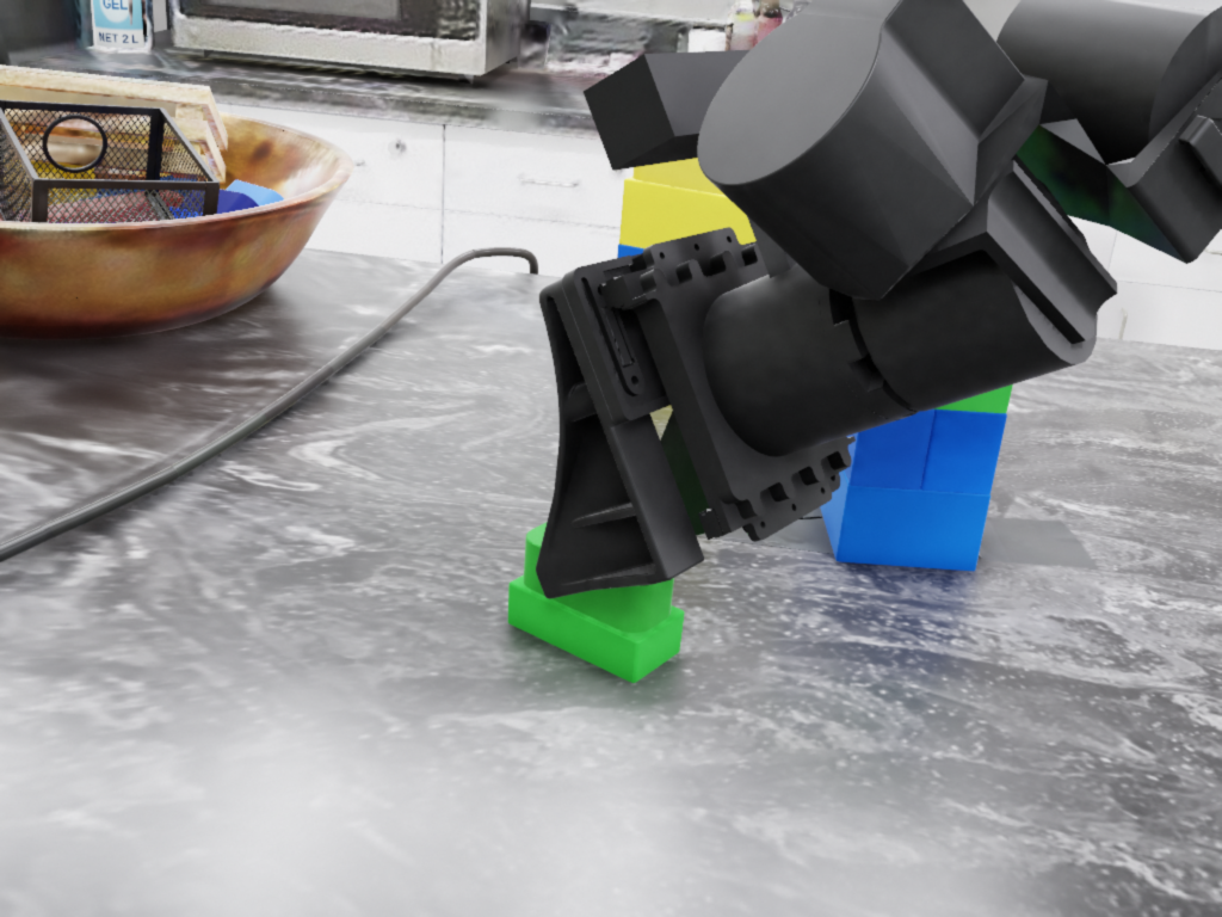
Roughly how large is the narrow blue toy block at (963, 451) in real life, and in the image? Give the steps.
Actual span ≈ 3.1 cm
Edges: (928, 445), (997, 458)
Apparent span = sqrt((997 - 928)^2 + (458 - 445)^2) = 70 px
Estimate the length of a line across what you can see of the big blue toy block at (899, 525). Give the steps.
Actual span ≈ 7.5 cm
Edges: (822, 513), (982, 539)
Apparent span = sqrt((982 - 822)^2 + (539 - 513)^2) = 162 px
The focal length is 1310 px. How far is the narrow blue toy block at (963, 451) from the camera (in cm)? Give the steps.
Depth = focal length * actual span / apparent span = 1310 * 3.1 / 70 = 58.0 cm
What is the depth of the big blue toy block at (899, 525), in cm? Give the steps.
Depth = focal length * actual span / apparent span = 1310 * 7.5 / 162 = 60.6 cm
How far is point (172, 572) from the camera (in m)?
0.54
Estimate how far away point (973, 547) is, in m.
0.58
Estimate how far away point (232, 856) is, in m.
0.39
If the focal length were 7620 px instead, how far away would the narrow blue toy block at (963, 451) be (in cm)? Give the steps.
Depth = focal length * actual span / apparent span = 7620 * 3.1 / 70 = 337.5 cm
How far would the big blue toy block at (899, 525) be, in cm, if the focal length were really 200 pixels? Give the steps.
Depth = focal length * actual span / apparent span = 200 * 7.5 / 162 = 9.3 cm
